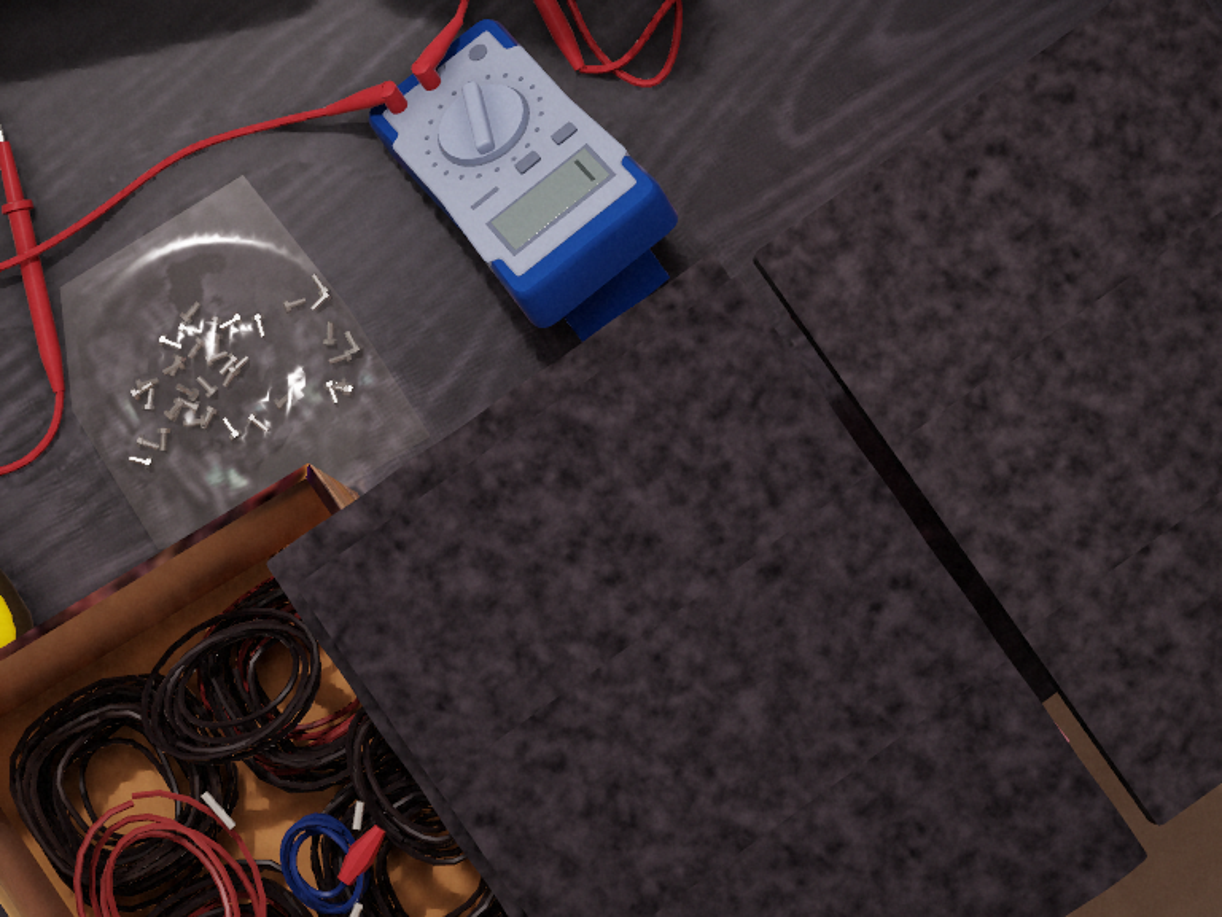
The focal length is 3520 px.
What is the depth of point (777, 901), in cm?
123.7
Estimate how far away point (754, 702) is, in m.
1.240
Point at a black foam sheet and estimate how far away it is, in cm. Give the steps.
Position in the image: (621, 690)
Edges: (501, 879), (943, 565)
Apparent span = sqrt((943 - 501)**2 + (879 - 565)**2) = 542 px
Actual span ~ 19.1 cm
Distance = focal length * actual span / apparent span = 3520 * 19.1 / 542 = 124.0 cm
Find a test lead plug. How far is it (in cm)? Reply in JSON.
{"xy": [365, 96], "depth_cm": 139.3}
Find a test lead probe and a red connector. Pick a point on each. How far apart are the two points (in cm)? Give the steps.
Test lead probe: pixel (45, 333), depth ~ 141.1 cm
Red connector: pixel (365, 852), depth ~ 133.0 cm
Gap in the image plane ~ 24.0 cm
Depth gap = 141.1 - 133.0 = 8.1 cm
Distance = sqrt(gap in the image plane**2 + depth gap**2) = sqrt(24.0**2 + 8.1**2) = 25.3 cm
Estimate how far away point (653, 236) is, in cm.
133.7
